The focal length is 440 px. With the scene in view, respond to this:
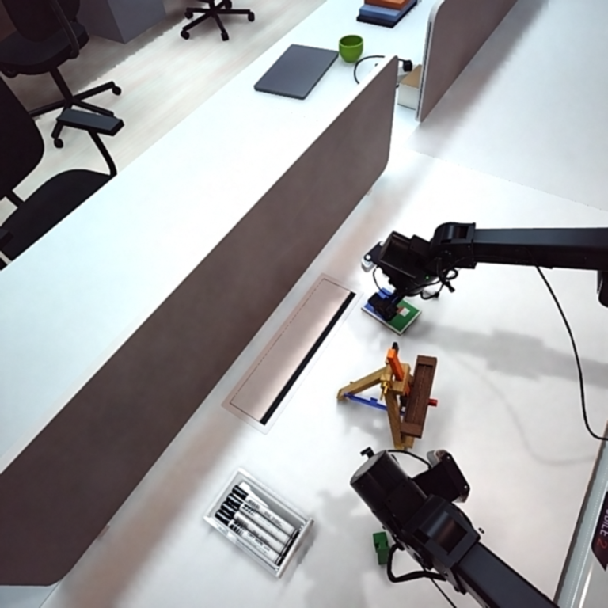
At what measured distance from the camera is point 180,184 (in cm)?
130.6

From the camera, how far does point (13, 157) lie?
5.345ft

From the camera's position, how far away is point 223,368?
2.996 feet

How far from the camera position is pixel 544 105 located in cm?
136.3

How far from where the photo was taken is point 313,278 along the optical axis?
1.07 m

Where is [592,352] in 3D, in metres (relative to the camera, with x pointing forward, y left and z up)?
(0.906, -0.593, -0.100)

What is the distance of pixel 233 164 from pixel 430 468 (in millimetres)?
1046

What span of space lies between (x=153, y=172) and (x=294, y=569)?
113.2cm

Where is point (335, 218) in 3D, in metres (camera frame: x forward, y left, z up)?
(1.078, -0.076, 0.208)

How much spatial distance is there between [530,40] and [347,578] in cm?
178.8

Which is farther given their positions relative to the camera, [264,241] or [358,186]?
[358,186]

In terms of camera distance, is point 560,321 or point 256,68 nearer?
point 560,321

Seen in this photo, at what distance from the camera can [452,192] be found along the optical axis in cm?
119.2

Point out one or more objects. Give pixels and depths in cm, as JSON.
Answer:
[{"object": "laptop", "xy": [294, 71], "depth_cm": 156.7}, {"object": "clear box", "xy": [269, 496], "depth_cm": 79.1}, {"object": "green pot", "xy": [346, 49], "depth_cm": 154.0}, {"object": "beige rectangular panel", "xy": [291, 345], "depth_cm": 97.4}, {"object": "wooden leg", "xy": [365, 385], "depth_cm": 79.1}, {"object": "dark brown wooden beam", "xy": [416, 418], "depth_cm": 74.6}]

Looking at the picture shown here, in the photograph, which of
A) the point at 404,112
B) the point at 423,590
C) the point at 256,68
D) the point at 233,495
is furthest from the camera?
the point at 256,68

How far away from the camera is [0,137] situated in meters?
1.58

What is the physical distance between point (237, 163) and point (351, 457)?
36.38 inches

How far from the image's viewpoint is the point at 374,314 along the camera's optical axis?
3.245 ft
